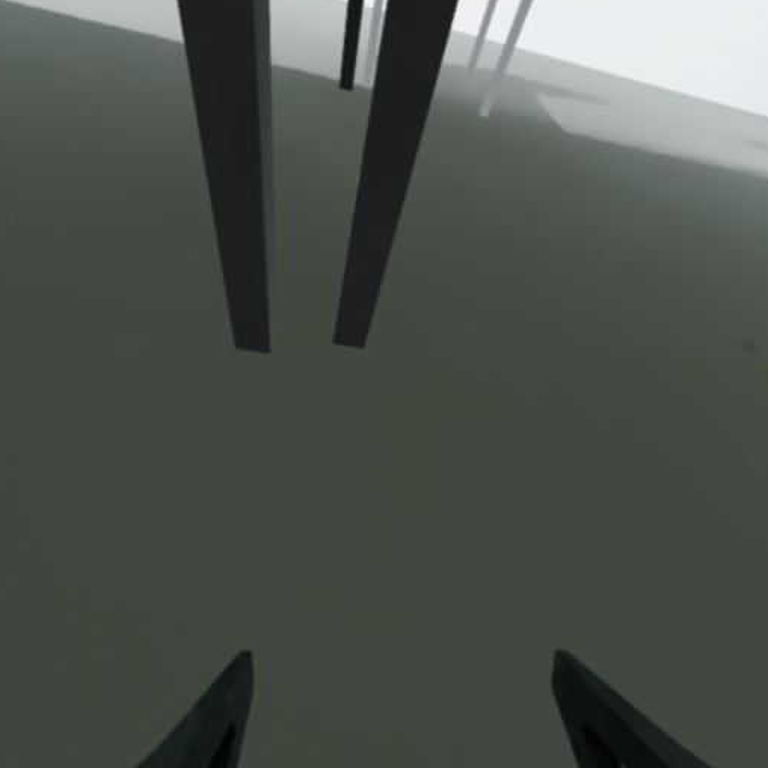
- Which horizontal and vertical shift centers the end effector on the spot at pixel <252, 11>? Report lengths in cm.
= left by 7.2; up by 26.0
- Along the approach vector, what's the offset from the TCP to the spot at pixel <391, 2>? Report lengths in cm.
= 15.4
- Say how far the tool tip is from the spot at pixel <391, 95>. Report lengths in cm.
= 30.6
